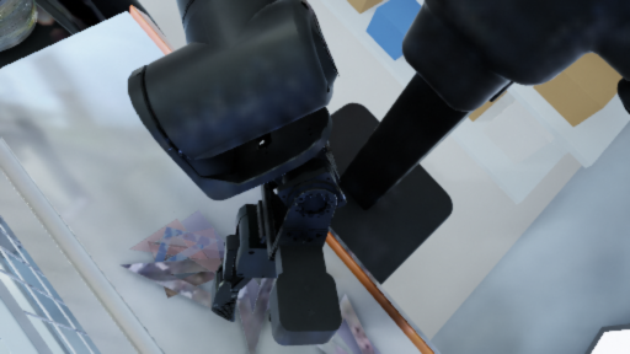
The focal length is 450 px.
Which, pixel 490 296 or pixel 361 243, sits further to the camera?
pixel 490 296

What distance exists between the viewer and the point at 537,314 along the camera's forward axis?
127.7cm

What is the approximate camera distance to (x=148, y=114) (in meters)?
0.284

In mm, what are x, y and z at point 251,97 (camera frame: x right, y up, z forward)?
(-39, 49, 278)

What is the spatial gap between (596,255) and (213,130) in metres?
1.380

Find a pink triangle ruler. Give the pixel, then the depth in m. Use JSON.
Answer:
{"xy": [191, 247], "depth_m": 0.577}

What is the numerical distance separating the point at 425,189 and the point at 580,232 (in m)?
0.542

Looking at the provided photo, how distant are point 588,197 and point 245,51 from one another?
192.5cm

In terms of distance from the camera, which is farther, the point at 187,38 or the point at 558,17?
the point at 558,17

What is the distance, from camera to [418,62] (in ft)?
2.474

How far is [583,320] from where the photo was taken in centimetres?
106.7

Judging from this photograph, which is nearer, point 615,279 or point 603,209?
point 615,279

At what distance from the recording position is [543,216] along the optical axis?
205.9cm

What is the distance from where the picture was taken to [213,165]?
12.66 inches

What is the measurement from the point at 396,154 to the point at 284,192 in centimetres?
95.0

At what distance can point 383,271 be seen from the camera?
4.908 feet

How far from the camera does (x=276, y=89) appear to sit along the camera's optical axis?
0.277 metres

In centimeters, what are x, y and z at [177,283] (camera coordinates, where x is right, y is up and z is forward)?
(-17.1, -13.2, 55.8)
